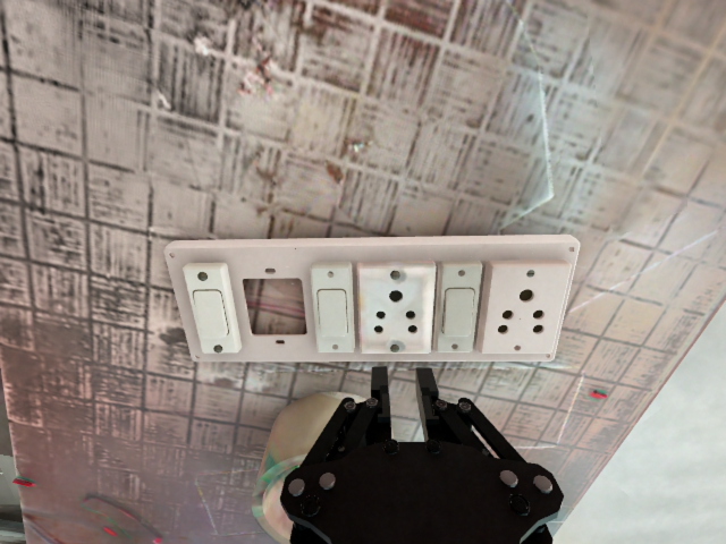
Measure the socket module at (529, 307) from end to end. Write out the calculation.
True size: about 4.4 cm
Edges: (481, 301), (561, 311)
Apparent size = sqrt((561 - 481)^2 + (311 - 301)^2) = 81 px
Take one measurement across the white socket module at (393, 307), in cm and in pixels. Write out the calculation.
True size: about 4.2 cm
Edges: (358, 307), (433, 307)
Apparent size = 433 - 358 = 75 px
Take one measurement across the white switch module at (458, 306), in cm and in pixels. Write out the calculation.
True size: about 2.3 cm
Edges: (435, 305), (477, 307)
Apparent size = sqrt((477 - 435)^2 + (307 - 305)^2) = 42 px
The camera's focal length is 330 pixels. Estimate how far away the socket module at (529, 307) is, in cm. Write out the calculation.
Distance from the camera = focal length * true size / apparent size = 330 * 4.4 / 81 = 17.9 cm
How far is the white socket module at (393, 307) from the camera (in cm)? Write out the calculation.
Distance from the camera = focal length * true size / apparent size = 330 * 4.2 / 75 = 18.5 cm
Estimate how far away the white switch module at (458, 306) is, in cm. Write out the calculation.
Distance from the camera = focal length * true size / apparent size = 330 * 2.3 / 42 = 18.1 cm
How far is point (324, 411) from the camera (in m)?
0.220
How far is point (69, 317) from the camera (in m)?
0.208
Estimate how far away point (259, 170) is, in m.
0.180
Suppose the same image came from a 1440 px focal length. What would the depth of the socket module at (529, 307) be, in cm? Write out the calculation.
Distance from the camera = focal length * true size / apparent size = 1440 * 4.4 / 81 = 78.2 cm
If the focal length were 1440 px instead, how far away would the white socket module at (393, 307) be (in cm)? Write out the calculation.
Distance from the camera = focal length * true size / apparent size = 1440 * 4.2 / 75 = 80.6 cm
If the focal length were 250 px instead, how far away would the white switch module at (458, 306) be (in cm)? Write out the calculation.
Distance from the camera = focal length * true size / apparent size = 250 * 2.3 / 42 = 13.7 cm
